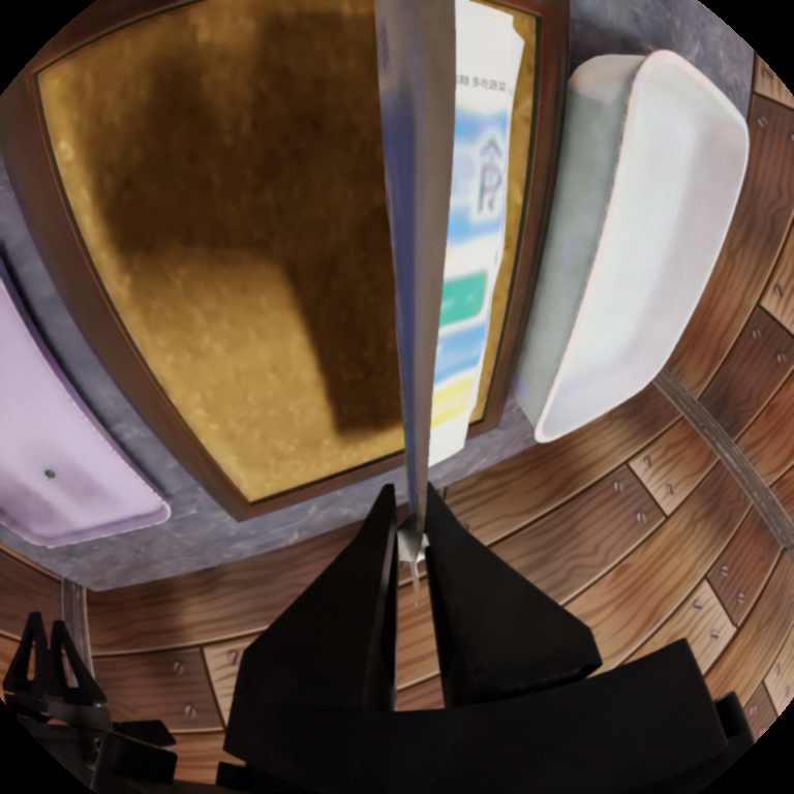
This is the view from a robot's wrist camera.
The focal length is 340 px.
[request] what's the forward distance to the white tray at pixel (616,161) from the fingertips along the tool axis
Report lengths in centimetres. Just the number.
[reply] 8.1
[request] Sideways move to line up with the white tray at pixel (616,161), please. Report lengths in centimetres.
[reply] 11.2 right
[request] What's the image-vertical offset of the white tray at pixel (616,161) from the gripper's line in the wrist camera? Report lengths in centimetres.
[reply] 13.1 up
